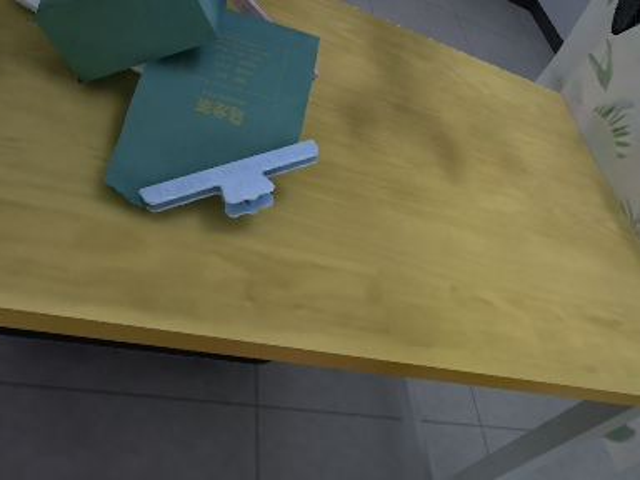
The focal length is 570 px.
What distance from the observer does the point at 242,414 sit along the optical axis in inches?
46.99

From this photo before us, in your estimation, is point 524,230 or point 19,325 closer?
point 19,325

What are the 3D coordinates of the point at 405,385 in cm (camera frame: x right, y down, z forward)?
(18.0, 30.6, 119.2)

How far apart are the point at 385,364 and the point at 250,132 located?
228 millimetres

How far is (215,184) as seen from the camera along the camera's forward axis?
465mm

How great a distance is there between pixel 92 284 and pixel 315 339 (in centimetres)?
16.9

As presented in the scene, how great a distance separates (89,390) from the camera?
1.096m

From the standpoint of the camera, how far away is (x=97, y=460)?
3.374 ft

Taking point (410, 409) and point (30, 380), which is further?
point (410, 409)

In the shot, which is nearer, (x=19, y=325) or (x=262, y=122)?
(x=19, y=325)

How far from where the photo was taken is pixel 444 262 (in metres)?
0.583

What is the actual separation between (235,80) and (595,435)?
665mm

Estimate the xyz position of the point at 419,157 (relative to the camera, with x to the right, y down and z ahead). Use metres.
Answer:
(0.120, -0.100, 0.685)

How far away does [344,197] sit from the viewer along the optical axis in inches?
22.77

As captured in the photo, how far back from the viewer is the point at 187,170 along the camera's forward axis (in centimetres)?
47.8

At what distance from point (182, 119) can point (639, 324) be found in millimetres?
568

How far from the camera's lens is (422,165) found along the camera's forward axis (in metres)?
0.677
